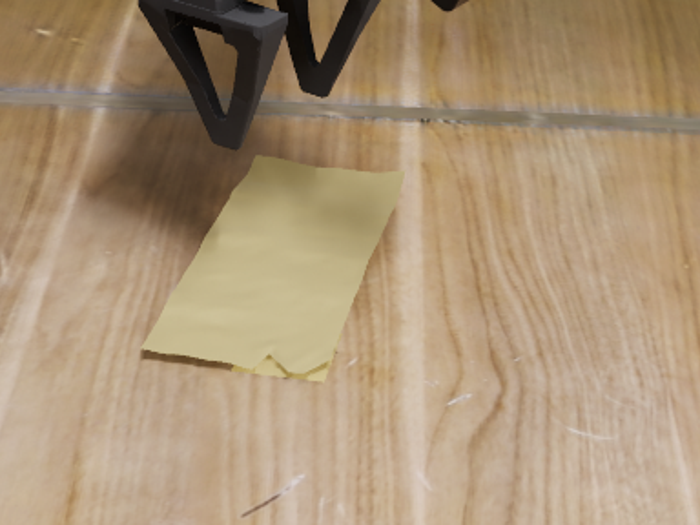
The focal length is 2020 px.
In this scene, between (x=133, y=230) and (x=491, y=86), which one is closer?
(x=133, y=230)

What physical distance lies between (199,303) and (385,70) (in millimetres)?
307

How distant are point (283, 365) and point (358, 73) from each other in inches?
13.25

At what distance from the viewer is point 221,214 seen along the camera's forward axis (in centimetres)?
99.5

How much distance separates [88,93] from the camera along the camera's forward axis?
3.703 ft

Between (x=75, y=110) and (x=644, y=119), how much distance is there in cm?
31.7

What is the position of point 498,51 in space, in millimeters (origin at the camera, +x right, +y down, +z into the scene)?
(89, -126, 1210)

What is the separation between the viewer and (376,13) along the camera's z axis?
1.256 m

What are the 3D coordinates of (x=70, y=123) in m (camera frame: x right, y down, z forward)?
(-0.151, -0.076, 1.093)

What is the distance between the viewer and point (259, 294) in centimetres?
92.7

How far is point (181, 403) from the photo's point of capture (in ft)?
2.789

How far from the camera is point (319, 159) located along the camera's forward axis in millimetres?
1067

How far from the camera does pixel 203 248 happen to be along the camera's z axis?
3.159ft

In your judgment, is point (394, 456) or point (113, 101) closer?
point (394, 456)

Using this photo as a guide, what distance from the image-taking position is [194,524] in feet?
2.543

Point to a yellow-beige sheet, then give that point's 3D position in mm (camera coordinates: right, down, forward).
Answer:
(307, 270), at (-20, 4, 948)

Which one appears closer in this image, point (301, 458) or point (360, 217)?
point (301, 458)

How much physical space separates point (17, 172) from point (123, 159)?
56 millimetres
